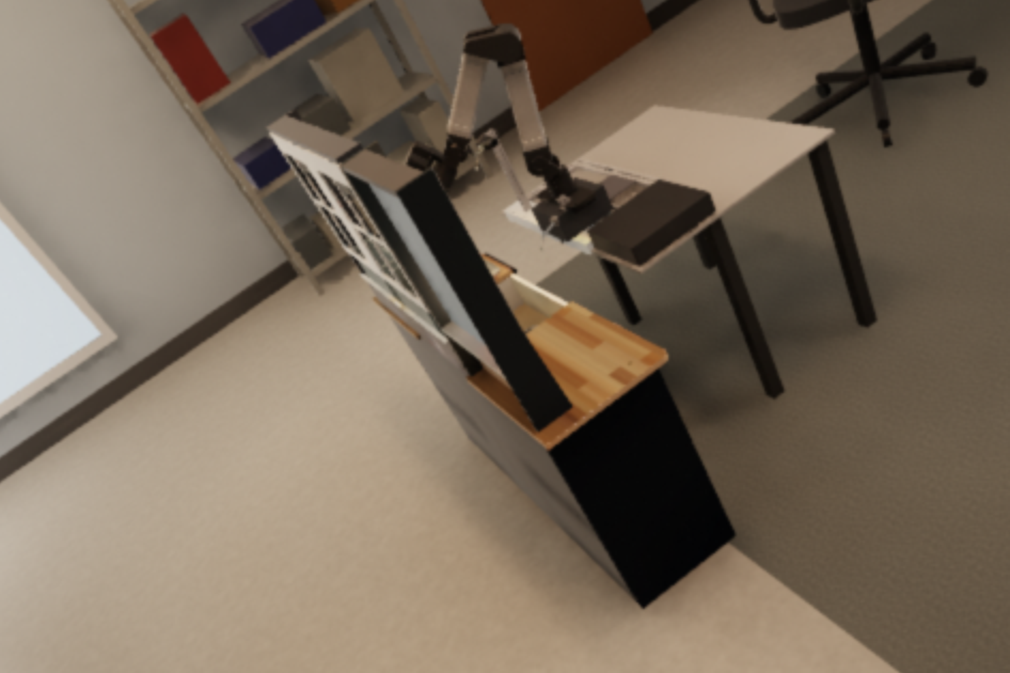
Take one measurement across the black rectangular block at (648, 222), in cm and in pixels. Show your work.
Physical span ≈ 24.1 cm
Edges: (606, 253), (697, 188)
Span in the image = sqrt((697 - 606)^2 + (253 - 188)^2) = 112 px
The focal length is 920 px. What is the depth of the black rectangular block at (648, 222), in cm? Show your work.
Depth = focal length * physical span / span in the image = 920 * 24.1 / 112 = 198.0 cm
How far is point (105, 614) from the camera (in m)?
3.071
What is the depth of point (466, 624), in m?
2.225
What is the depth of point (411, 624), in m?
2.319
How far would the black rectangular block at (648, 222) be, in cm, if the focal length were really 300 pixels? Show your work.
Depth = focal length * physical span / span in the image = 300 * 24.1 / 112 = 64.6 cm
